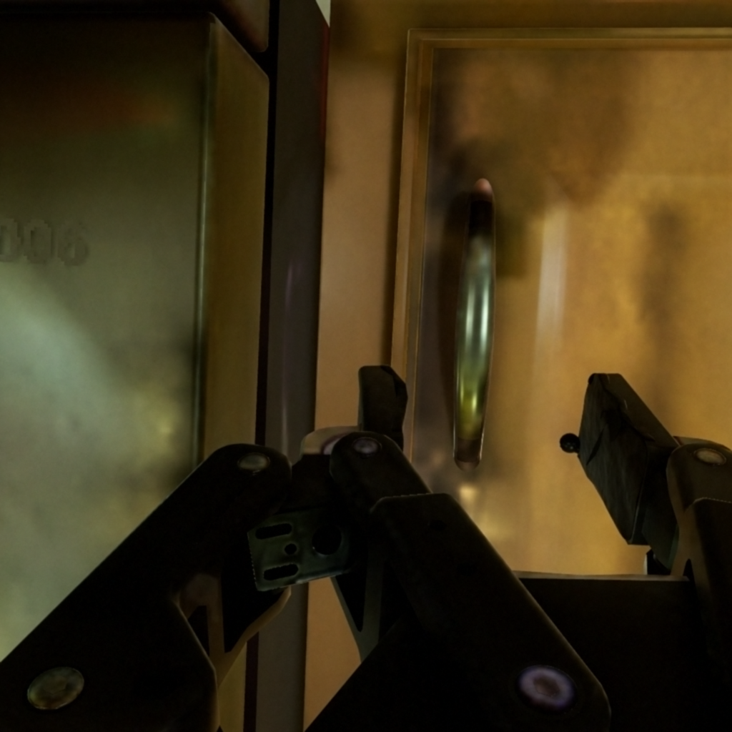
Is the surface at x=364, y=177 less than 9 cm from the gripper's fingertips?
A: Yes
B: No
B: No

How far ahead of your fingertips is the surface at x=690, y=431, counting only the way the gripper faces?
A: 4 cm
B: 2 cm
A: 4 cm

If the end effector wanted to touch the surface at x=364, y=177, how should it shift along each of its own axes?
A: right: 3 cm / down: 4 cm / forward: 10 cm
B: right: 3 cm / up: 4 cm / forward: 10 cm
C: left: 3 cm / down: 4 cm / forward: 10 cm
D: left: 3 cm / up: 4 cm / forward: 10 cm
D: left: 3 cm / up: 4 cm / forward: 10 cm

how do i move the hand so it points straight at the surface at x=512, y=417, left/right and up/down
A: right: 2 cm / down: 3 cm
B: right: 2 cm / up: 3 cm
A: right: 2 cm / down: 3 cm

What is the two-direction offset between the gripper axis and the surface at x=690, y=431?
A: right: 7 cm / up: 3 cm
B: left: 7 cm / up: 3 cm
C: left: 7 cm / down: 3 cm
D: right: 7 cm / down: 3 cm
D: right: 7 cm / down: 3 cm

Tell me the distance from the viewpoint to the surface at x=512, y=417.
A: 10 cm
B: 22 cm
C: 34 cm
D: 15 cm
B: 22 cm

